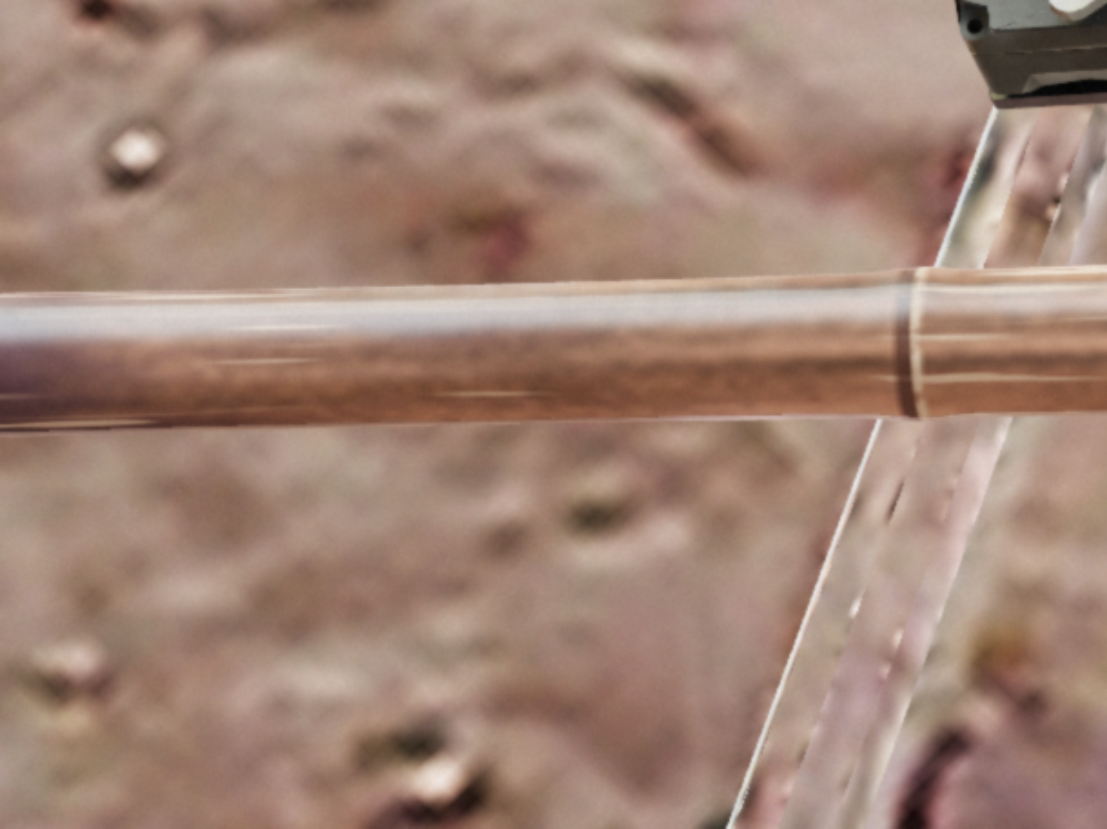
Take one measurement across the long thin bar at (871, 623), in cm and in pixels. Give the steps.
True span ≈ 2.0 cm
Edges: (811, 601), (930, 645)
Span in pixels = √((930 − 811)² + (645 − 601)²) = 127 px
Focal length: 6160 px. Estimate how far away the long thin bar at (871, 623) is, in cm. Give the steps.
Distance from the camera = focal length × true span / span in pixels = 6160 × 2.0 / 127 = 97.0 cm
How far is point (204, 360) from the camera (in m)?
0.912
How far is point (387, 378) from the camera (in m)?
0.909
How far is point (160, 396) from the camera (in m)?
0.914
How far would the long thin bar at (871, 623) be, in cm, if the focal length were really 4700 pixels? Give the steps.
Distance from the camera = focal length × true span / span in pixels = 4700 × 2.0 / 127 = 74.0 cm
